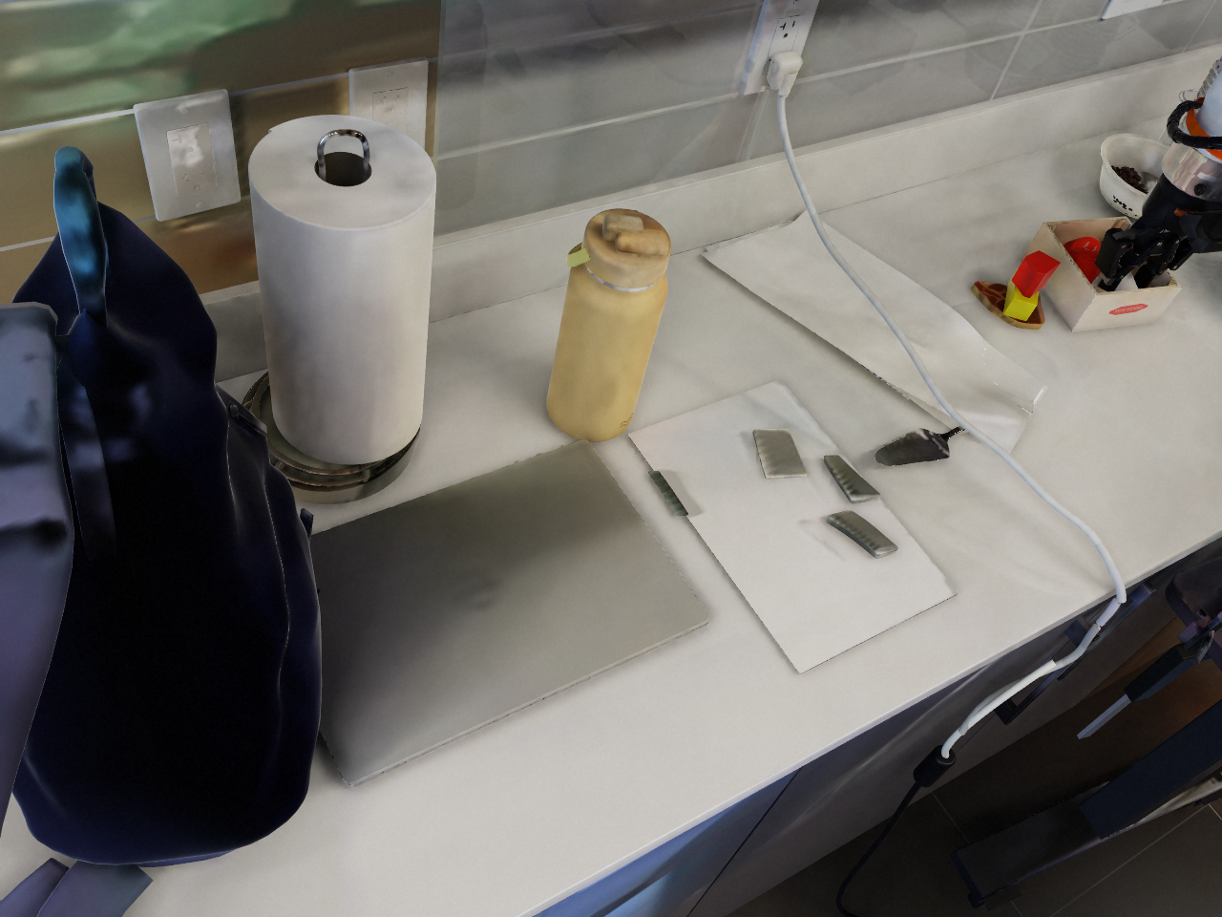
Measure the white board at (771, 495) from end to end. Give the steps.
Physical size ≈ 30.0 cm
Edge pixels: (702, 406), (879, 634)
Apparent size = sqrt((879 - 702)^2 + (634 - 406)^2) = 289 px
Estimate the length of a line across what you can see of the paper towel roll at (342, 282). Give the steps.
Physical size ≈ 30.3 cm
Edge pixels: (342, 114), (342, 463)
Apparent size = 463 - 114 = 349 px
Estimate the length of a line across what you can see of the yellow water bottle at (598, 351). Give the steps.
Physical size ≈ 9.0 cm
Edge pixels: (556, 344), (648, 361)
Apparent size = sqrt((648 - 556)^2 + (361 - 344)^2) = 94 px
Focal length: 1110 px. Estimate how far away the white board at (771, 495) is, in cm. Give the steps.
Depth = focal length * physical size / apparent size = 1110 * 30.0 / 289 = 115.2 cm
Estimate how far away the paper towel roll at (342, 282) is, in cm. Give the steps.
Depth = focal length * physical size / apparent size = 1110 * 30.3 / 349 = 96.4 cm
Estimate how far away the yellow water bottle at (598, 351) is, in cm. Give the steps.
Depth = focal length * physical size / apparent size = 1110 * 9.0 / 94 = 106.3 cm
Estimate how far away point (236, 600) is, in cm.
75.4
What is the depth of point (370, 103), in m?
0.958
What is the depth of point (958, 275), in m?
1.402
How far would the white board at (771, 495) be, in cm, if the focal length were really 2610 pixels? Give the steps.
Depth = focal length * physical size / apparent size = 2610 * 30.0 / 289 = 270.9 cm
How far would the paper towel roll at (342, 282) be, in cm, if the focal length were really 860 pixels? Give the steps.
Depth = focal length * physical size / apparent size = 860 * 30.3 / 349 = 74.7 cm
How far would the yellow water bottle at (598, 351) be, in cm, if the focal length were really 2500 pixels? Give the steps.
Depth = focal length * physical size / apparent size = 2500 * 9.0 / 94 = 239.4 cm
